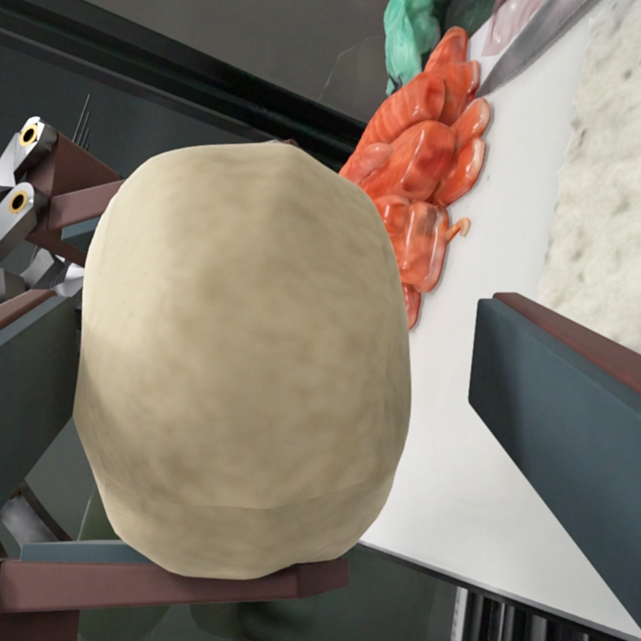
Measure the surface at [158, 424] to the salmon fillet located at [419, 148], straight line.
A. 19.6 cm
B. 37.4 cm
B.
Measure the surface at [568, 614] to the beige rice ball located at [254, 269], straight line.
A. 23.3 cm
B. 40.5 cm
A.
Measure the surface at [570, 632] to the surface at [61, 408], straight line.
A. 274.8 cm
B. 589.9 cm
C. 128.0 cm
C.
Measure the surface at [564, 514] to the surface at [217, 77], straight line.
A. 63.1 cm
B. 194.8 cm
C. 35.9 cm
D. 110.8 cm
D.
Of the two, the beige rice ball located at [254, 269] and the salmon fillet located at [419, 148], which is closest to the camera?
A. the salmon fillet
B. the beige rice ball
B.
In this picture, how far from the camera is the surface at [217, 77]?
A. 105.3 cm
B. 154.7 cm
A.
